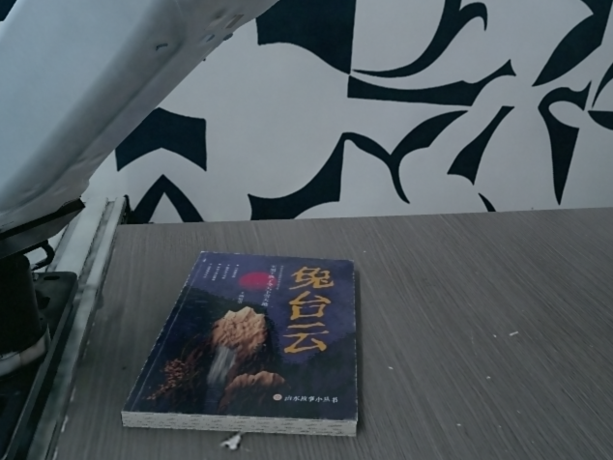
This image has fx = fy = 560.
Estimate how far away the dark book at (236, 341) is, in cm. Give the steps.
True size ≈ 14.4 cm
Edge pixels: (157, 338), (355, 347)
Size in the image = √((355 − 157)² + (347 − 338)²) = 198 px
Distance = focal length × true size / size in the image = 560 × 14.4 / 198 = 40.7 cm
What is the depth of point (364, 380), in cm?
40.2
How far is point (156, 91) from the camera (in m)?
0.222
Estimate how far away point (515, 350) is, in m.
0.450
